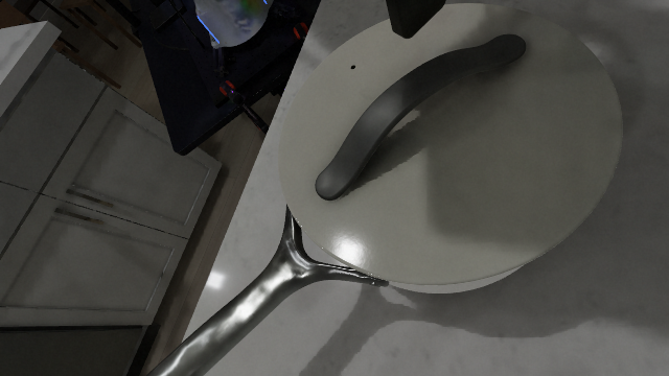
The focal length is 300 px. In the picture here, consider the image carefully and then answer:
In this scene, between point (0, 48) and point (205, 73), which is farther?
point (0, 48)

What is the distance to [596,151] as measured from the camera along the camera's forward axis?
0.15 metres

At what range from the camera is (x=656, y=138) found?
0.24 metres

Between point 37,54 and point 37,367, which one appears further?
point 37,367

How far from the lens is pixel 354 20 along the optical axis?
1.384 ft

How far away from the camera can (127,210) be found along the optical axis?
4.012 feet

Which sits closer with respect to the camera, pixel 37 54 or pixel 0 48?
pixel 37 54

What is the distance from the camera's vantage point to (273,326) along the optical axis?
0.29 metres

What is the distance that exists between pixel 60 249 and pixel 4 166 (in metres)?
0.32

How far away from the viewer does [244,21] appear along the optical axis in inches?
26.92

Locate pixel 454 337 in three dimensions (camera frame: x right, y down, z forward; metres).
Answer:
(0.095, 0.119, 0.239)

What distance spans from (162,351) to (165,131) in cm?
102.1

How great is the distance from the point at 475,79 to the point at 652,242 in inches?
7.18

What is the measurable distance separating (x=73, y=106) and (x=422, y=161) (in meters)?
1.28

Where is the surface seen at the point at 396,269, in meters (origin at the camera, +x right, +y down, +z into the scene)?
(0.033, 0.043, 0.160)

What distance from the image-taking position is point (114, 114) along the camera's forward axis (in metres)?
1.14

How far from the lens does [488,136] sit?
0.559 ft
